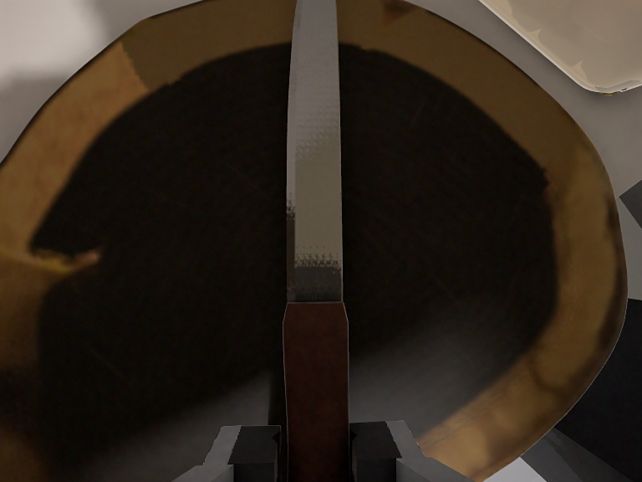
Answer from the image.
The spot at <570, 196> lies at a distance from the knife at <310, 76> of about 0.11 m.
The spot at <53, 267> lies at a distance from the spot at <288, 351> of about 0.09 m.
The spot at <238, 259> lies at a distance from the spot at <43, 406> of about 0.08 m.
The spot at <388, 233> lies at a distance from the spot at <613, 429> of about 0.21 m.
